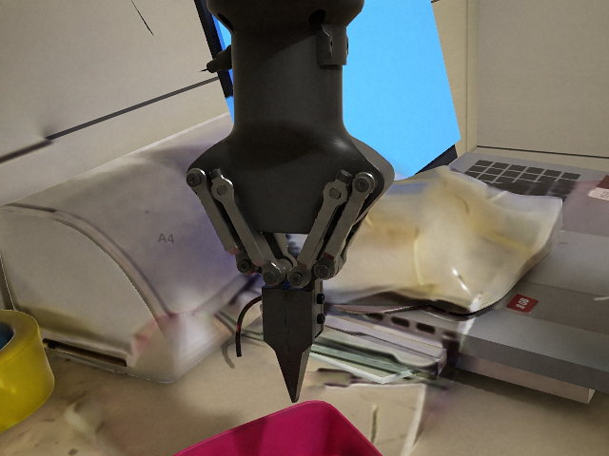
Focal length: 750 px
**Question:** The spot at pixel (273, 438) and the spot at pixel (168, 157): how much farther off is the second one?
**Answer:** About 235 millimetres.

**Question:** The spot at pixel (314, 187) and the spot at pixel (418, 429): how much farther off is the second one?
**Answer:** About 162 millimetres.

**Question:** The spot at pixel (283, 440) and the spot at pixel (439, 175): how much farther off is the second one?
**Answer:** About 160 millimetres.

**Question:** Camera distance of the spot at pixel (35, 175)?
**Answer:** About 646 millimetres.

